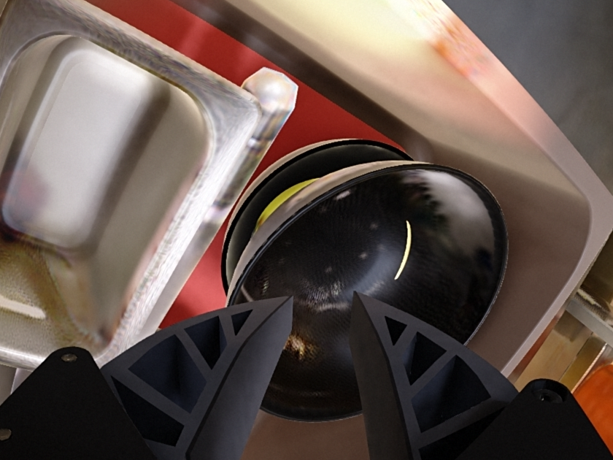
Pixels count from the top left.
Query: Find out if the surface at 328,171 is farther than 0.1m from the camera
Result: yes
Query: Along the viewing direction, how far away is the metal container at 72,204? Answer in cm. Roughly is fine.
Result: 27cm or so.
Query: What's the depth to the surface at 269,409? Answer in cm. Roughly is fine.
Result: 25cm or so.
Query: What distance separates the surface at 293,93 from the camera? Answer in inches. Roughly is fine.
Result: About 8in.
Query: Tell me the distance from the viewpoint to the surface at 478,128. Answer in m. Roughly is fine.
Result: About 0.22m from the camera.
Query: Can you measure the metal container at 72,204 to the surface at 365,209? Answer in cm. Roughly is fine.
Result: Estimated: 18cm.
